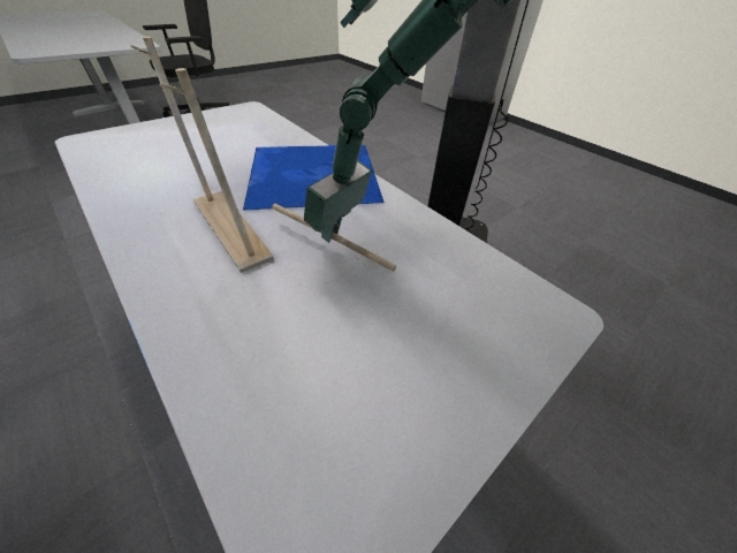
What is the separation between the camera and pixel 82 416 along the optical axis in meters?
1.227

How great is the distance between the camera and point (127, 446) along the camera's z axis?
1157 millimetres

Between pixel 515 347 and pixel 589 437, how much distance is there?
952 millimetres

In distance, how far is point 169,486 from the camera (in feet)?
3.520

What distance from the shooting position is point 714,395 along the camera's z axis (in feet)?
4.274

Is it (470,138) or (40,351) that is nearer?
(470,138)

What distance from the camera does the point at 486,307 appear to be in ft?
2.198

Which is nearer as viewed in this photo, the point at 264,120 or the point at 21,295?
the point at 264,120

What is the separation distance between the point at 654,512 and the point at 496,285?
1.074 meters

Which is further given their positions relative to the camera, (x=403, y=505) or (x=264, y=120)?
(x=264, y=120)

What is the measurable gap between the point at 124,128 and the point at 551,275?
2147mm

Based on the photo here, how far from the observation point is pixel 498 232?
2072 mm

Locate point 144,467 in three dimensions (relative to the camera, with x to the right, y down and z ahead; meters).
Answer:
(-0.758, 0.650, 1.112)

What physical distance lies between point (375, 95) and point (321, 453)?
1.857 feet

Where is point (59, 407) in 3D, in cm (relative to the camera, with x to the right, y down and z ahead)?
(-116.4, 49.5, 125.0)

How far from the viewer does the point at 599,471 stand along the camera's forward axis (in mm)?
1102

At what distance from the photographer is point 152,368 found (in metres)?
0.563
